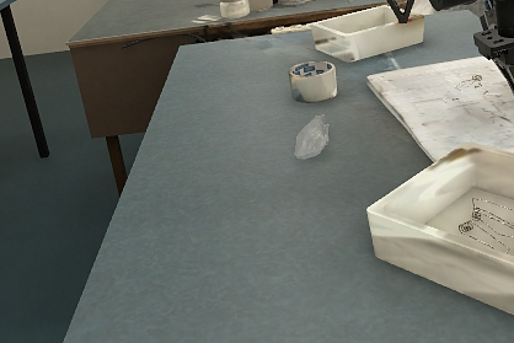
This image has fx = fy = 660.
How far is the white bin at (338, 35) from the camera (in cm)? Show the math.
Real span ≈ 24.2 cm
Edge pixels: (314, 46), (424, 19)
Apparent span = √((424 - 314)² + (46 - 19)²) = 113 px
Depth = focal length × real span / apparent span = 660 × 24.2 / 113 = 141.3 cm
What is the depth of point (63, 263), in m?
2.182
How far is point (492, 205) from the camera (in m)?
0.779
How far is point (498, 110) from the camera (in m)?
1.016
